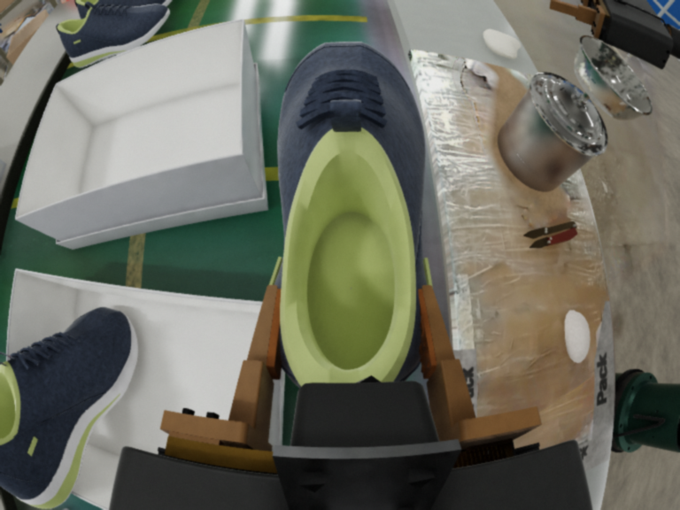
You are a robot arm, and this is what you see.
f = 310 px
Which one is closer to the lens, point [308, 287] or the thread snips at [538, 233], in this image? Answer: point [308, 287]
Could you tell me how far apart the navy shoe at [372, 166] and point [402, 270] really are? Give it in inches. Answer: 1.7
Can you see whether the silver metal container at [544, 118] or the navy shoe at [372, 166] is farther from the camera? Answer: silver metal container
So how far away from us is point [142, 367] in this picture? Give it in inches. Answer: 12.3
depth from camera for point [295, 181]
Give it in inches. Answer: 5.1
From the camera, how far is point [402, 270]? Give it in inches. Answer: 4.9
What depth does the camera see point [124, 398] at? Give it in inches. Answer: 11.7
